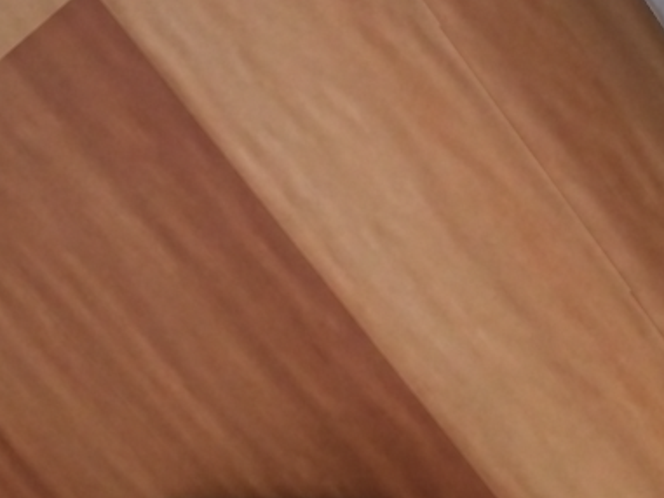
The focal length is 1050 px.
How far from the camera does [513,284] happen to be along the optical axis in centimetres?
13.1

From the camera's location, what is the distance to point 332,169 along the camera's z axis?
12.7 cm

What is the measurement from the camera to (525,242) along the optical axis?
0.130m

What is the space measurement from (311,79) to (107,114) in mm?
25

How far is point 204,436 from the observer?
133 mm

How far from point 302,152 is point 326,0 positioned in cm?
1.8

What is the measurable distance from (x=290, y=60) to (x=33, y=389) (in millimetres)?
52

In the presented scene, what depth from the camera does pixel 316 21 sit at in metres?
0.124

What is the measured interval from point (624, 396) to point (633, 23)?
46 millimetres

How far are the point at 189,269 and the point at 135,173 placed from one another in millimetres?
13

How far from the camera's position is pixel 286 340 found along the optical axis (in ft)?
0.430

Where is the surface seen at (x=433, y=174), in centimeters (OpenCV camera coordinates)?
(1.2, -0.9, 12.8)

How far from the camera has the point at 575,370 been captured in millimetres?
133

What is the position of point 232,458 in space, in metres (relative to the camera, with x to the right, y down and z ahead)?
(-0.013, 0.027, 0.134)

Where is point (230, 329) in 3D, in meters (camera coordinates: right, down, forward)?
(-0.013, 0.010, 0.131)

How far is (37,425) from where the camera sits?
132 millimetres

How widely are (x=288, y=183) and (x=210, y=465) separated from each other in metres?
0.038

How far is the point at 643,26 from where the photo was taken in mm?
126
